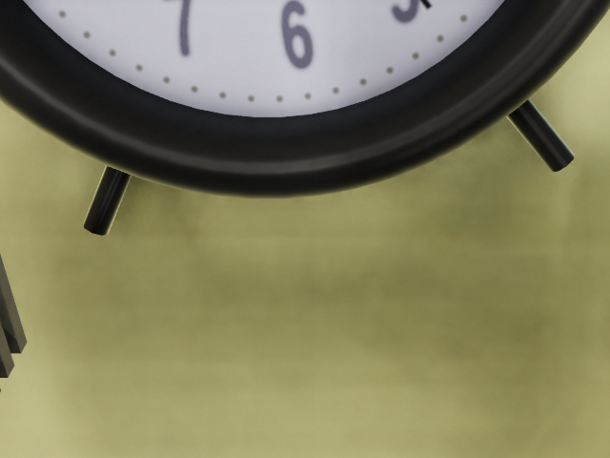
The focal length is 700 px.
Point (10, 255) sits 5 inches from the camera.
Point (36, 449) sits 6 inches from the camera.
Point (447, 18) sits 3 inches from the camera.
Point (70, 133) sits 3 inches from the camera.
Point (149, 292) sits 5 inches from the camera.
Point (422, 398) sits 5 inches from the camera.
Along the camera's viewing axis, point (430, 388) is 5 inches out.
